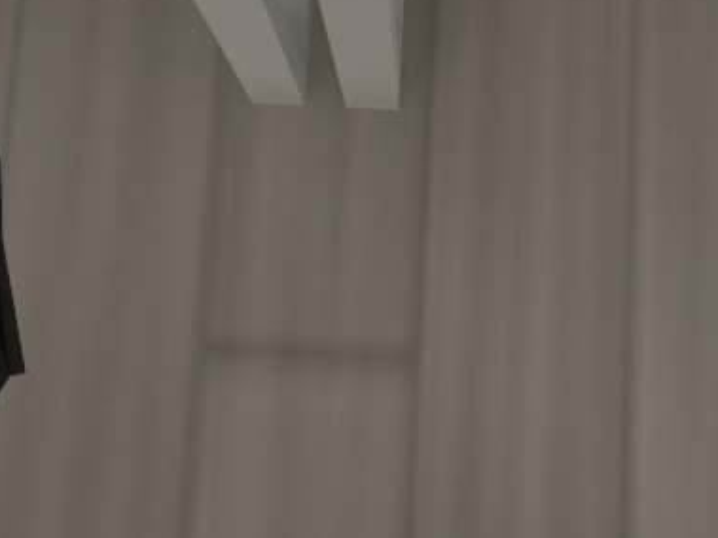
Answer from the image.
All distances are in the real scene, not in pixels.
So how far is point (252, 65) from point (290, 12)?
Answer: approx. 9.3 cm
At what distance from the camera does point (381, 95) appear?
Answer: approx. 73.6 cm
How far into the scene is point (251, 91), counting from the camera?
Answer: approx. 74.9 cm
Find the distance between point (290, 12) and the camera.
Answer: approx. 76.0 cm
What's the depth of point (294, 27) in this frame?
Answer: approx. 75.8 cm
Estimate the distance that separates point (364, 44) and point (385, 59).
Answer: approx. 2.9 cm
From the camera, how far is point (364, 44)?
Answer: approx. 63.2 cm
